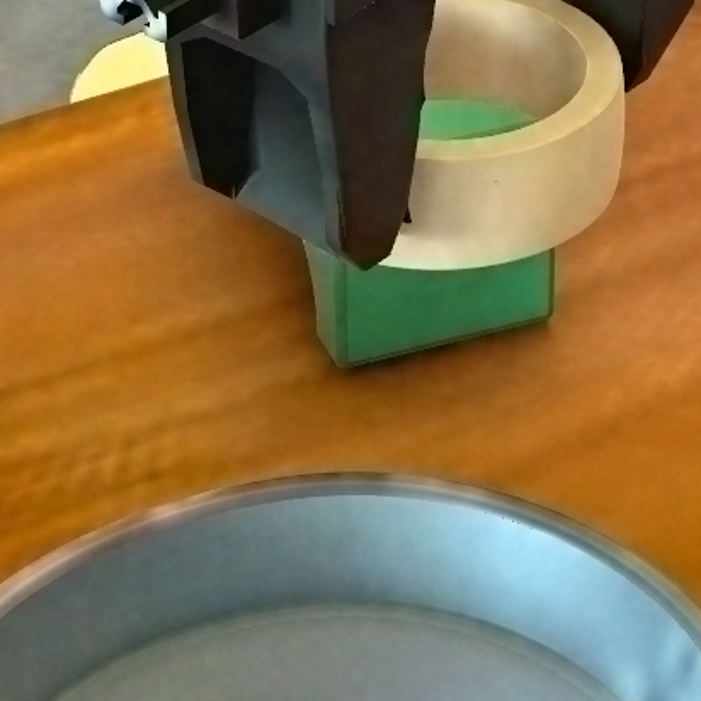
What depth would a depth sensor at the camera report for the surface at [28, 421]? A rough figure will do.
About 45 centimeters

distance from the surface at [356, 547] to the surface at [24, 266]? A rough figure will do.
About 18 centimeters

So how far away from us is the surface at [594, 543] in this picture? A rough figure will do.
About 30 centimeters

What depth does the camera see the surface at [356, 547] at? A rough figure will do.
About 31 centimeters

